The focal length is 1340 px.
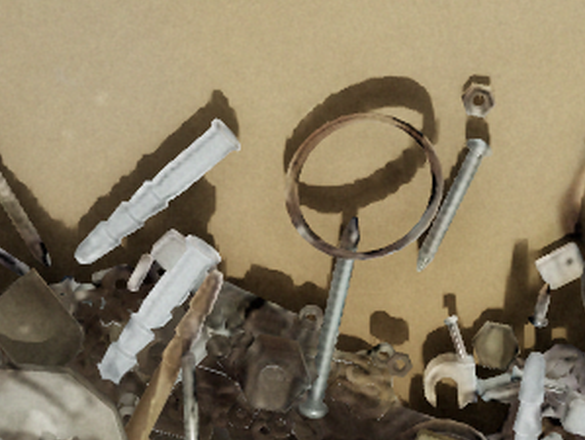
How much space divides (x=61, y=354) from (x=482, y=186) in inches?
3.35

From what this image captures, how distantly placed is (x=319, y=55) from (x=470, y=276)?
52mm

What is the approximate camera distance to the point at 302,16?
252mm

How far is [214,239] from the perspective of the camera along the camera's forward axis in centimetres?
26.3

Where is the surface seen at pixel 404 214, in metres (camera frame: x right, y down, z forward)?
(0.022, -0.001, 0.258)

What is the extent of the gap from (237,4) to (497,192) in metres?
0.061

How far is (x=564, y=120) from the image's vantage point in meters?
0.252

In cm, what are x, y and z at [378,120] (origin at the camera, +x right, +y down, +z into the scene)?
(1.6, -1.9, 24.9)

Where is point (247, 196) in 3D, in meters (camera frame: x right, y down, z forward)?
(-0.009, -0.005, 0.260)

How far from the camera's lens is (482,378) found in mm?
265

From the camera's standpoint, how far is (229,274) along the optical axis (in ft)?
0.867

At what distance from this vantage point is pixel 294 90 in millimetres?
255

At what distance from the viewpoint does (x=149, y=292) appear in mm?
265

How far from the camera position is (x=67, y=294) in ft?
0.858

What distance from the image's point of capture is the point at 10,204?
0.855ft

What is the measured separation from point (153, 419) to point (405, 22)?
8.8 centimetres
